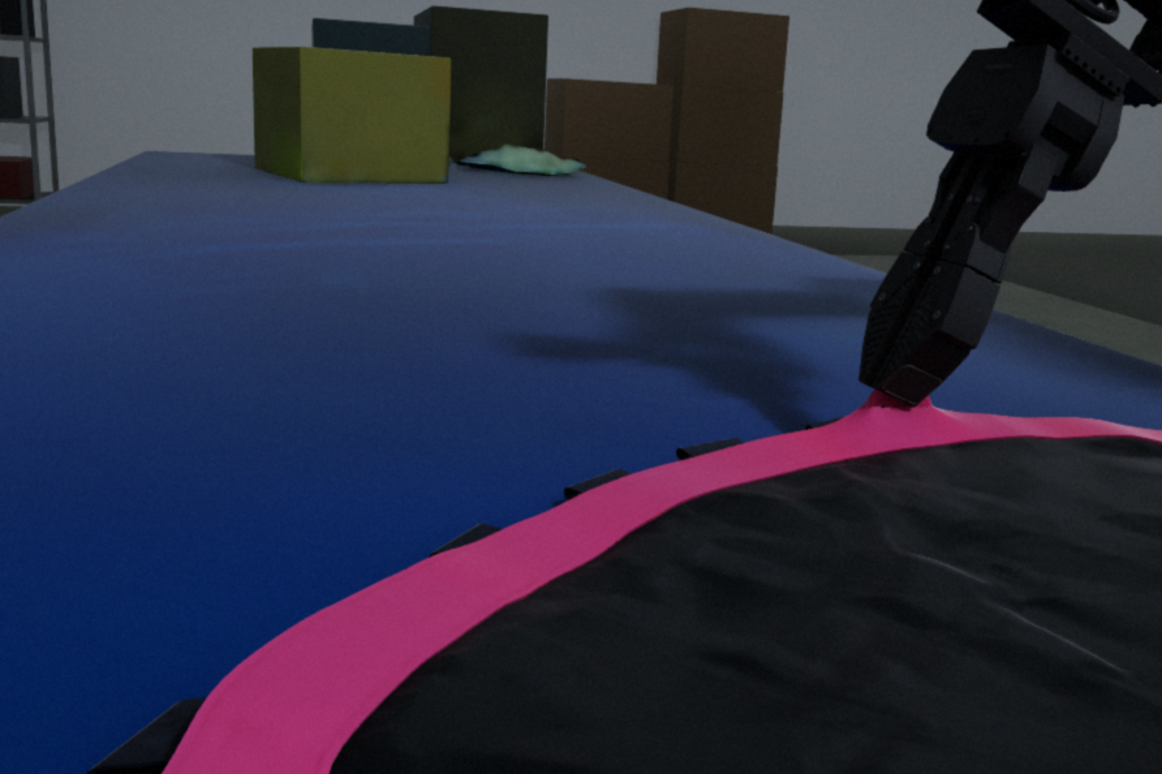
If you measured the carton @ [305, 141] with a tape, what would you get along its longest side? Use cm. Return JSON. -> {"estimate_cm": 40}
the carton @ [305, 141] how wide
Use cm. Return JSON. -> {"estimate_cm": 24}
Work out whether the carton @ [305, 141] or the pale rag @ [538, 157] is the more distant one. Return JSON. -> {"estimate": "pale rag"}
